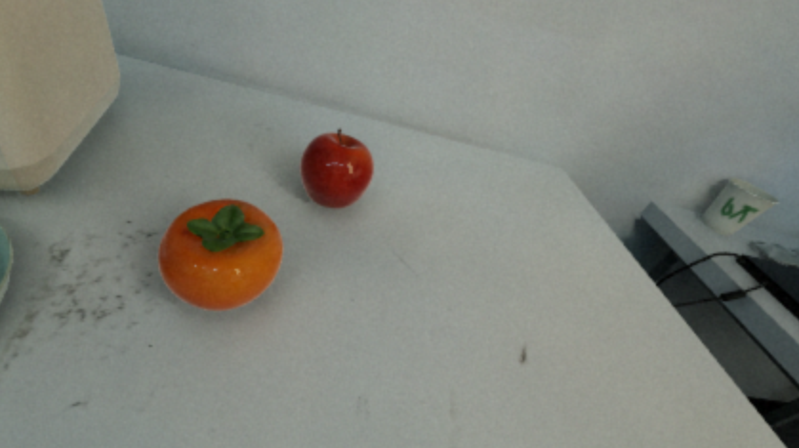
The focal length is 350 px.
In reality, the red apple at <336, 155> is 0.079m wide.
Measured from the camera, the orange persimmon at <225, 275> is 0.223m away.
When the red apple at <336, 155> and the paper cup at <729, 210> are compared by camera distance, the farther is the paper cup.
